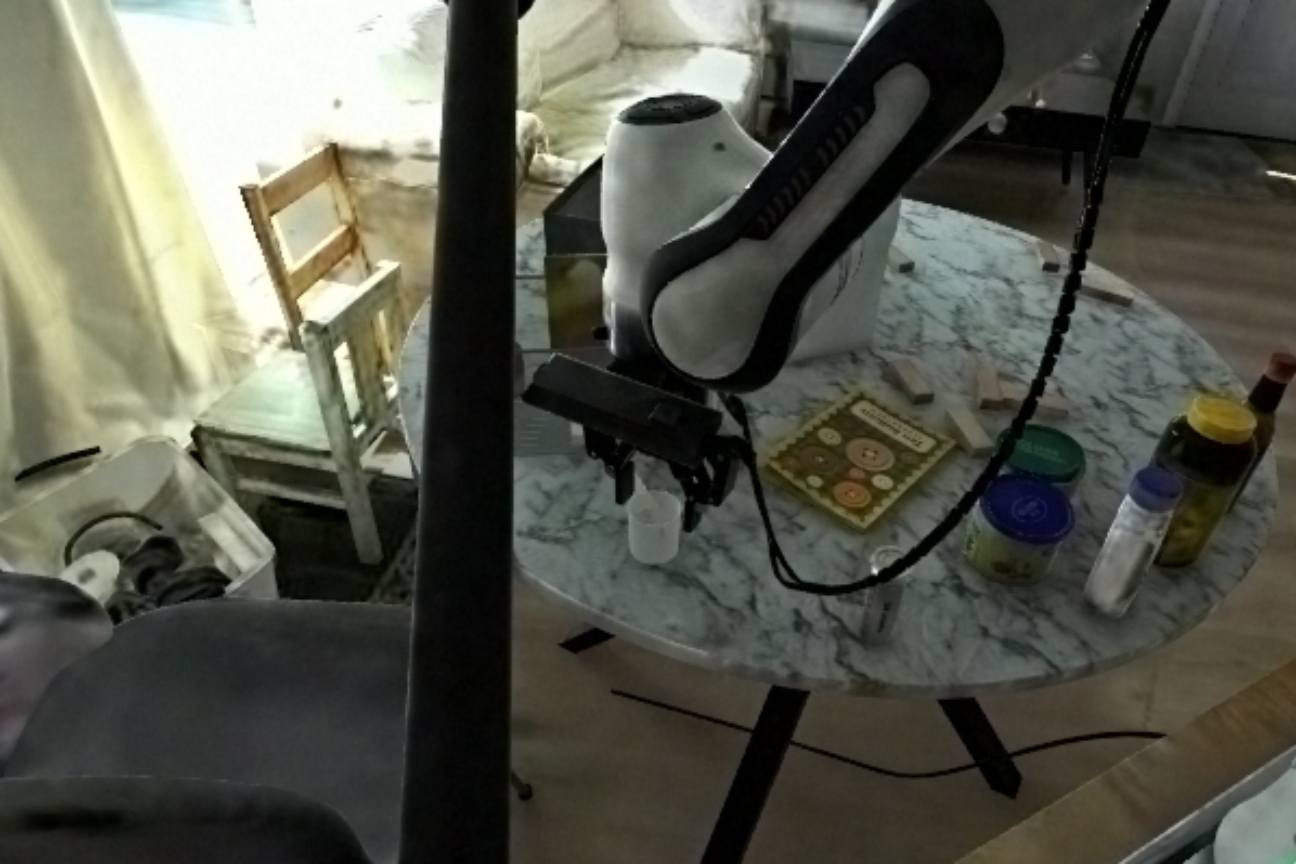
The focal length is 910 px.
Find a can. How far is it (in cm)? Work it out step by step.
Pixel: (998, 564)
Edges: (967, 530), (1048, 573)
Span in the image = sqrt((1048 - 967)^2 + (573 - 530)^2) = 92 px
Physical span ≈ 8.4 cm
Depth = focal length * physical span / span in the image = 910 * 8.4 / 92 = 83.1 cm
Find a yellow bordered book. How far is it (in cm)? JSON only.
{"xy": [863, 444], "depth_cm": 96.1}
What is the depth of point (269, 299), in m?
1.940
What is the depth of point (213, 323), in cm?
185.5
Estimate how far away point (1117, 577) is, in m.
0.788
